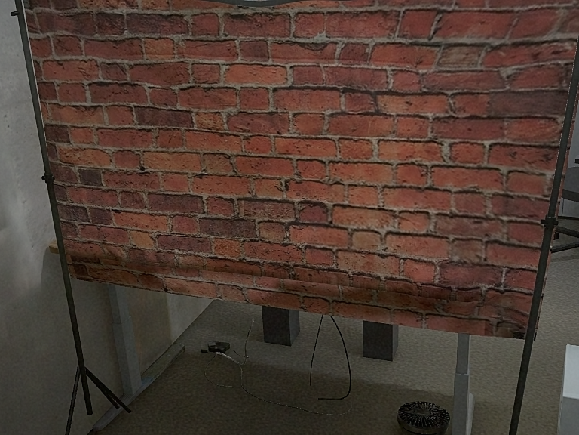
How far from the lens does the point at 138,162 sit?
7.164 feet

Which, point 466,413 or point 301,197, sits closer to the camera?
point 301,197

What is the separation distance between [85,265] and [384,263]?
1.079 meters

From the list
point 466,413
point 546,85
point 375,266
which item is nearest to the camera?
point 546,85

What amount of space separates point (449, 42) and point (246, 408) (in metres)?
1.825

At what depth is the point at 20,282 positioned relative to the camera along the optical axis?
7.885 feet

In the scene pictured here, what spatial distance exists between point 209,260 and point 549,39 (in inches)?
47.24

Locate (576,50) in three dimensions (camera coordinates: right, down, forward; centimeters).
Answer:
(67.6, -39.3, 164.1)

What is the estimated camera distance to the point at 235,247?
2.208 meters

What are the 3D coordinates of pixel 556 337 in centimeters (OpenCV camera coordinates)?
(128.5, 57.8, 334.9)

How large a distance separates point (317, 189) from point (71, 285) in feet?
3.763

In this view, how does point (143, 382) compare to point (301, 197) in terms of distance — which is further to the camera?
point (143, 382)

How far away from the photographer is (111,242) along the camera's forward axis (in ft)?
7.745

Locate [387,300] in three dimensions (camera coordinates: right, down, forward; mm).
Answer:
(297, 251, 2102)

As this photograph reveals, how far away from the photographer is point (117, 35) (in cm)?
203.4

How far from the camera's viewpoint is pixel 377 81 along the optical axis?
1.881m

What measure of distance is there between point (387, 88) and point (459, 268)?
548 millimetres

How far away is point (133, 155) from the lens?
217.8 cm

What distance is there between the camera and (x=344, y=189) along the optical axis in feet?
6.674

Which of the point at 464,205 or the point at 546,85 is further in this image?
the point at 464,205

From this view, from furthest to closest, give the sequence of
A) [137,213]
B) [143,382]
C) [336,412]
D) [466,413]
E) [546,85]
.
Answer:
1. [143,382]
2. [336,412]
3. [466,413]
4. [137,213]
5. [546,85]

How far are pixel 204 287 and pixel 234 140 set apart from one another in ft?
1.780

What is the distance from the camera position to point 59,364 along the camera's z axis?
8.645 ft
